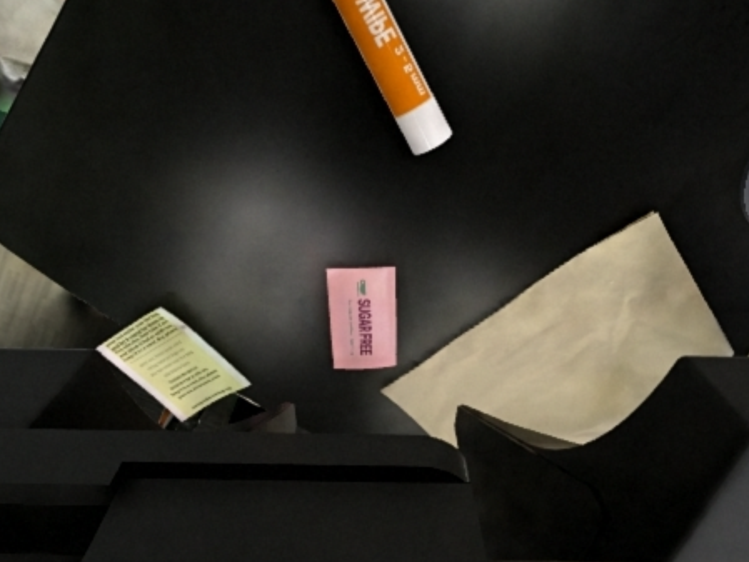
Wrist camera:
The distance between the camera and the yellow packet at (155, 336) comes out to 228 millimeters.
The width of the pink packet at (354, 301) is 33 millimeters.
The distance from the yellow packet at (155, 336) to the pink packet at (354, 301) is 104 millimeters.
